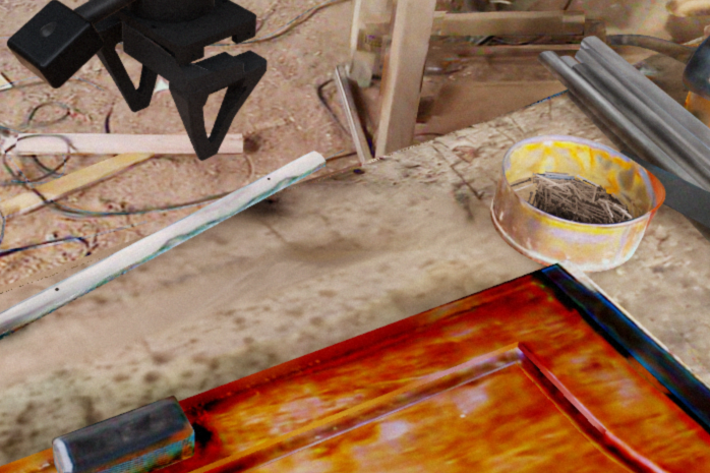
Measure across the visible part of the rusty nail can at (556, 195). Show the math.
Physical size: about 11.8 cm
Opposite edges: (501, 168), (641, 238)
Apparent size = sqrt((641 - 501)^2 + (238 - 168)^2) = 157 px
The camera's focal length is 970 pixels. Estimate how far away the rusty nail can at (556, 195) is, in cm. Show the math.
Depth = focal length * physical size / apparent size = 970 * 11.8 / 157 = 72.9 cm
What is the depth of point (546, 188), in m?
0.780
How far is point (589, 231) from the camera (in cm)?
69.1
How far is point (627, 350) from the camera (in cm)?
61.0
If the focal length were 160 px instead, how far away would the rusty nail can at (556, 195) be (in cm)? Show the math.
Depth = focal length * physical size / apparent size = 160 * 11.8 / 157 = 12.0 cm
